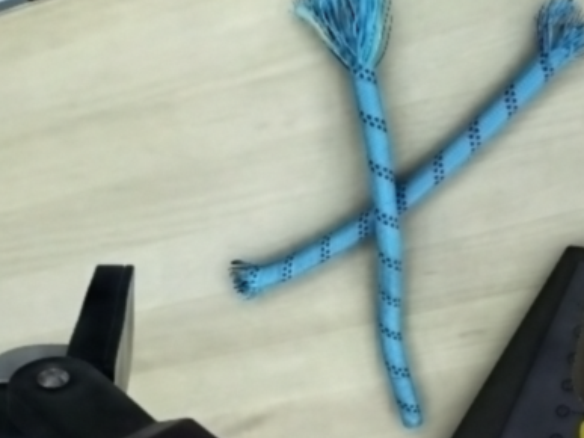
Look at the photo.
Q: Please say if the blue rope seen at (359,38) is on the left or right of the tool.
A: It's right for the blue rope seen at (359,38).
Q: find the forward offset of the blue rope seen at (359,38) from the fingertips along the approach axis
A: Something like 26.5cm.
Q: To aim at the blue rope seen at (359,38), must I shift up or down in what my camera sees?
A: Nudge it up.
